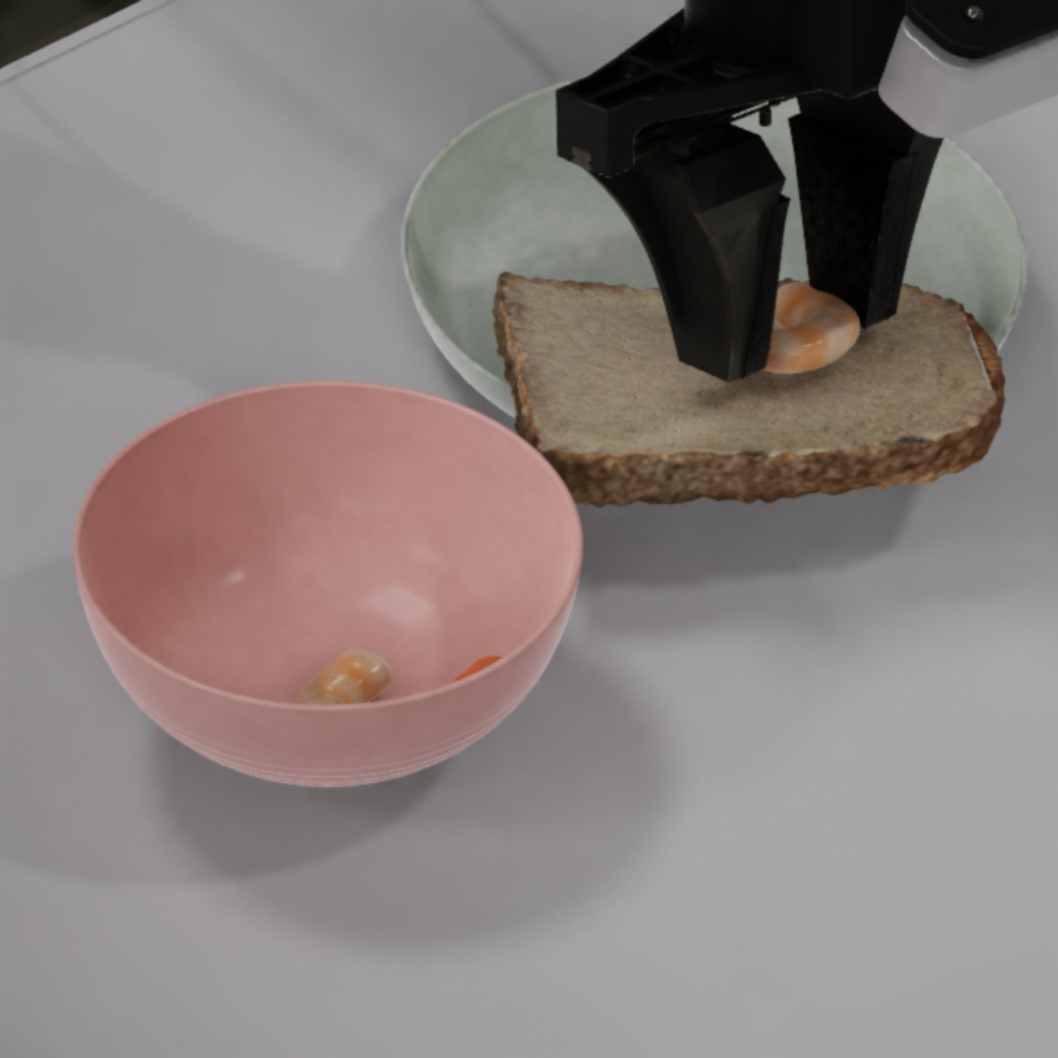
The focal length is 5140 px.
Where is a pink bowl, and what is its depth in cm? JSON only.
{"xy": [469, 525], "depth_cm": 137.3}
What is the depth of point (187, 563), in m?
1.363
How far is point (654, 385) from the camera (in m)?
1.408
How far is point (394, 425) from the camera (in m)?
1.372
